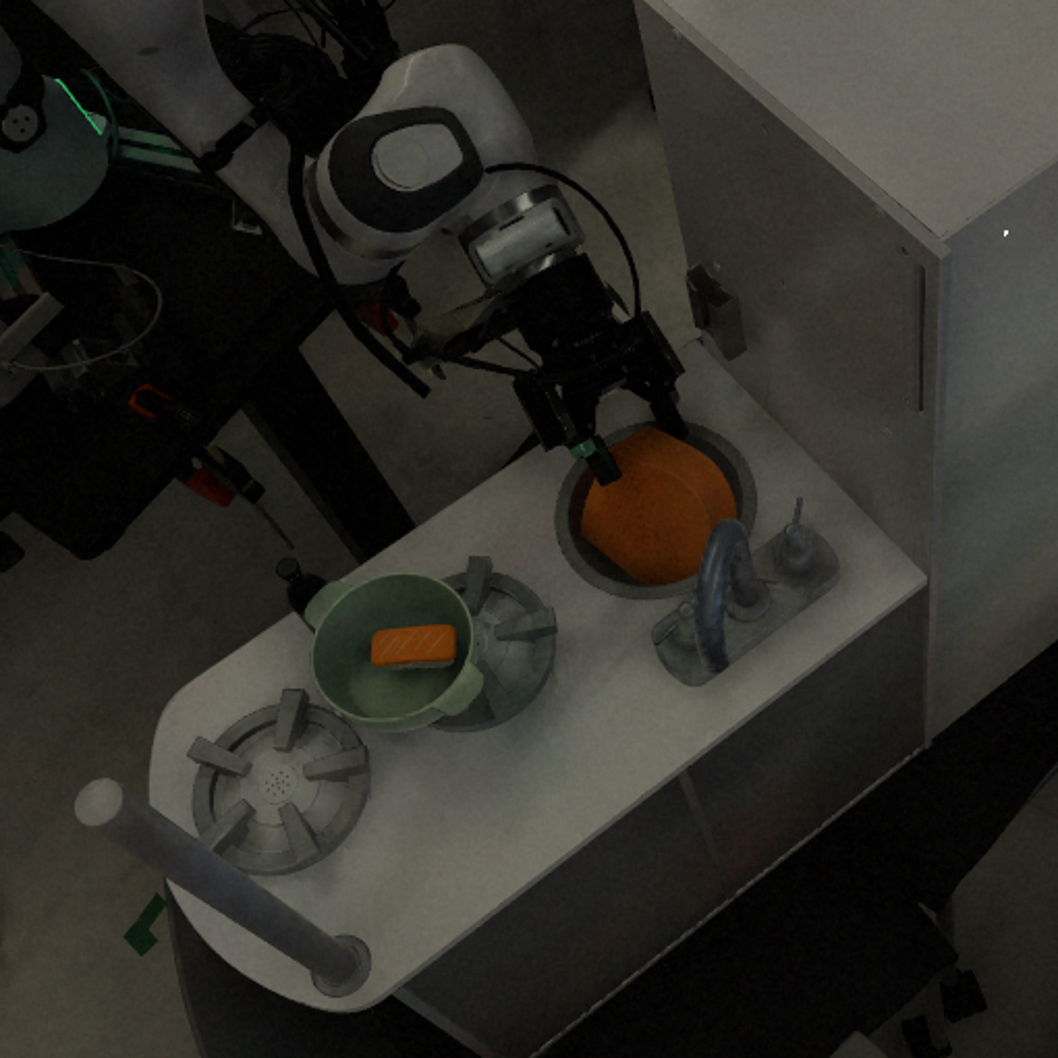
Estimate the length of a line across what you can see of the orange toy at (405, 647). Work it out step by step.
True span ~ 6.2 cm
Edge pixels: (371, 649), (456, 645)
Span in the image = sqrt((456 - 371)**2 + (649 - 645)**2) = 85 px
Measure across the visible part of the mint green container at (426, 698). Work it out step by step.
True span ~ 12.2 cm
Edge pixels: (309, 665), (476, 639)
Span in the image = sqrt((476 - 309)**2 + (665 - 639)**2) = 169 px
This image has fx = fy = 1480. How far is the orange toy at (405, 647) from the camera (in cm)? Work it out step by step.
Distance from the camera = focal length * true span / span in the image = 1480 * 6.2 / 85 = 108.0 cm
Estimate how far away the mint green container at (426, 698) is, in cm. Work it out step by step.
Distance from the camera = focal length * true span / span in the image = 1480 * 12.2 / 169 = 106.8 cm
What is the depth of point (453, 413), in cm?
235.9
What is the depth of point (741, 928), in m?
1.45
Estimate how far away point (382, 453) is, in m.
2.34
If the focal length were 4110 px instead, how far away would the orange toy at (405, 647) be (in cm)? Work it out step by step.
Distance from the camera = focal length * true span / span in the image = 4110 * 6.2 / 85 = 299.8 cm
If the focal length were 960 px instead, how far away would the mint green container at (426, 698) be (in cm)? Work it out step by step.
Distance from the camera = focal length * true span / span in the image = 960 * 12.2 / 169 = 69.3 cm
